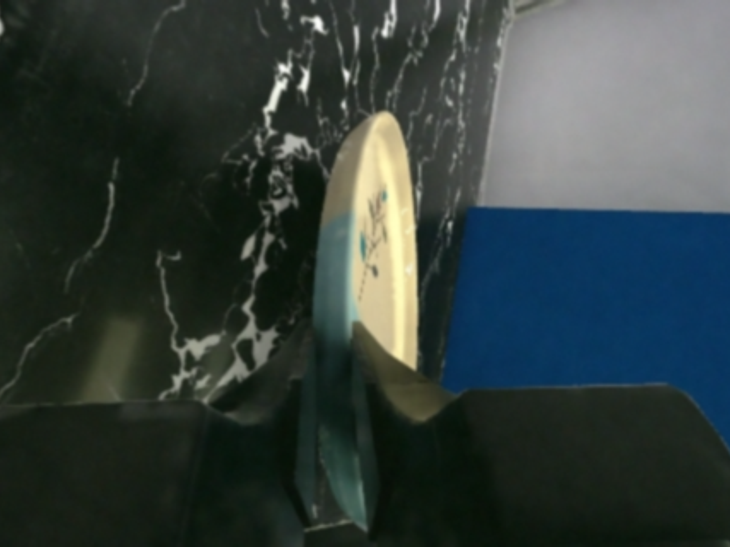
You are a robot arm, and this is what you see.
<question>Distance of pixel (x=582, y=257) from the lens in centimetres? Tell me briefly.</question>
<answer>About 37.7cm.</answer>
<question>Distance of pixel (x=395, y=178) from the lens in centimetres? Tell me briefly.</question>
<answer>About 27.0cm.</answer>
<question>Distance of pixel (x=31, y=361) from the lens in centimetres? Tell me briefly.</question>
<answer>About 13.0cm.</answer>
<question>Distance of pixel (x=341, y=120) from the lens in centimetres? Tell me briefly.</question>
<answer>About 26.0cm.</answer>
<question>Distance of pixel (x=429, y=151) from the lens in centimetres? Tell me briefly.</question>
<answer>About 36.1cm.</answer>
<question>Distance of pixel (x=315, y=305) from the lens in centimetres? Tell me briefly.</question>
<answer>About 13.0cm.</answer>
<question>What depth would a depth sensor at the camera report for pixel (x=508, y=233) in centimetres? Answer in a sentence.</question>
<answer>I'd say 40.5cm.</answer>
